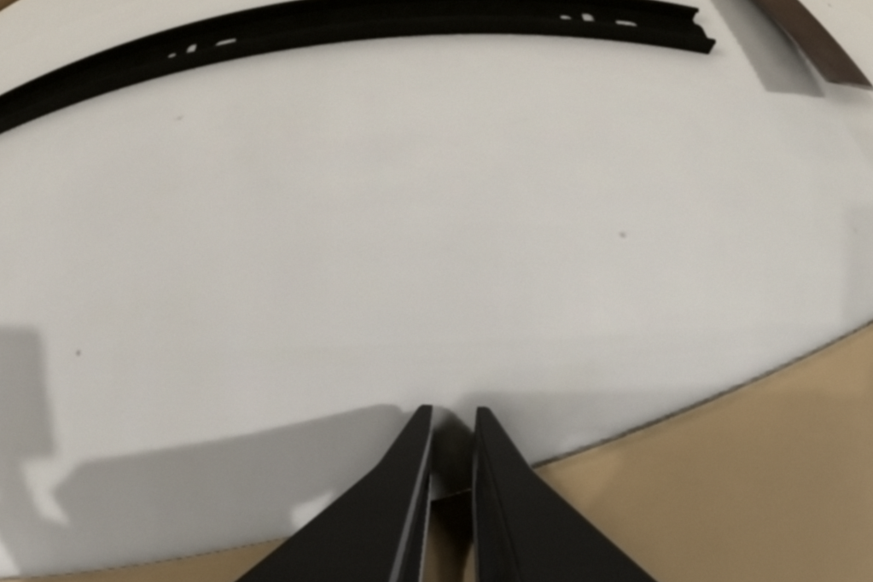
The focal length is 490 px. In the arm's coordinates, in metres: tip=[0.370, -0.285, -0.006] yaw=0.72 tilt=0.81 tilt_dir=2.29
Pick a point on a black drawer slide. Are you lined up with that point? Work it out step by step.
Black drawer slide: at (122, 66)
Where the gripper would land if lowered straight down: (453, 425)
Error right in the picture ~ -0.145 m
Error up in the picture ~ 0.138 m
Picture right, in the arm's axes = (cos(yaw), sin(yaw)) = (cos(0.72), sin(0.72)) = (0.752, 0.659)
Picture up, in the arm's axes = (-sin(yaw), cos(yaw)) = (-0.659, 0.752)
Move = error right * picture right + error up * picture up = -0.145 * (0.752, 0.659) + 0.138 * (-0.659, 0.752) = (-0.200, 0.008) m
Goal = tip + move = (0.370, -0.285) + (-0.200, 0.008) = (0.170, -0.277) m
Distance to move = sqrt((-0.200)**2 + 0.008**2) = 0.200 m
Lined up (within 0.02 m)? 0.200 >= 0.02, so no
